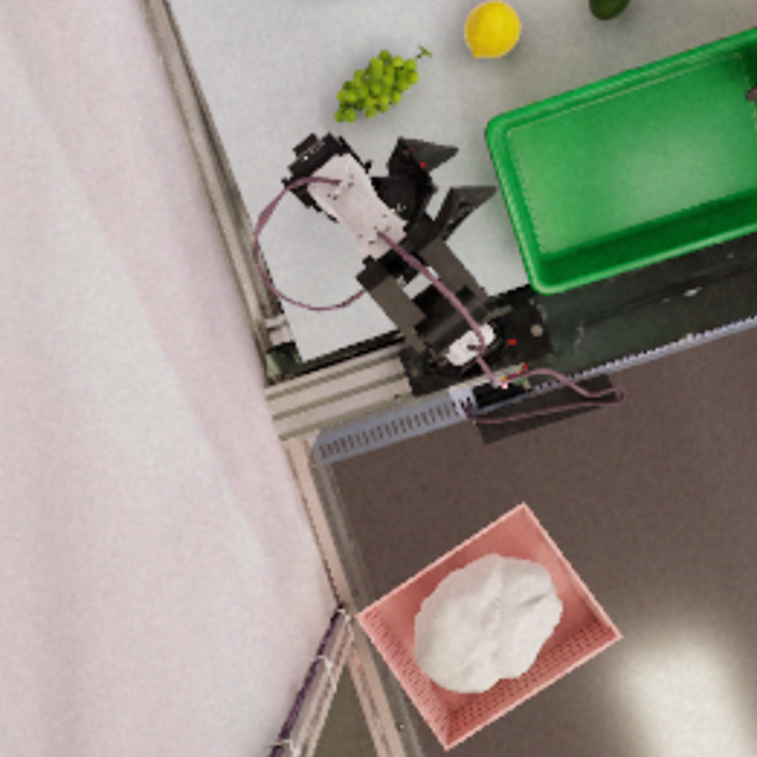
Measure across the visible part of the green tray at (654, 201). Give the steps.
True size ≈ 25.3 cm
Edges: (630, 69), (686, 251)
Size in the image = √((686 − 630)² + (251 − 69)²) = 190 px
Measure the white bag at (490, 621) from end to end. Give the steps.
True size ≈ 20.0 cm
Edges: (415, 659), (553, 590)
Size in the image = √((553 − 415)² + (659 − 590)²) = 154 px
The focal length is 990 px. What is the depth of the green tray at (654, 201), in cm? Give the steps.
Distance = focal length × true size / size in the image = 990 × 25.3 / 190 = 131.8 cm
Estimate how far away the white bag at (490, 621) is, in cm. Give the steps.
Distance = focal length × true size / size in the image = 990 × 20.0 / 154 = 128.6 cm
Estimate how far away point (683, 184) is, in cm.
134.0
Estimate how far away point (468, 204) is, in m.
1.255
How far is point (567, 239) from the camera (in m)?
1.372
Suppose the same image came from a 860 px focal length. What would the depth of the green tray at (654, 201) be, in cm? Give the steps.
Distance = focal length × true size / size in the image = 860 × 25.3 / 190 = 114.5 cm
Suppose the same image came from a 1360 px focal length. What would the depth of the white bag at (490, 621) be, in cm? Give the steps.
Distance = focal length × true size / size in the image = 1360 × 20.0 / 154 = 176.6 cm
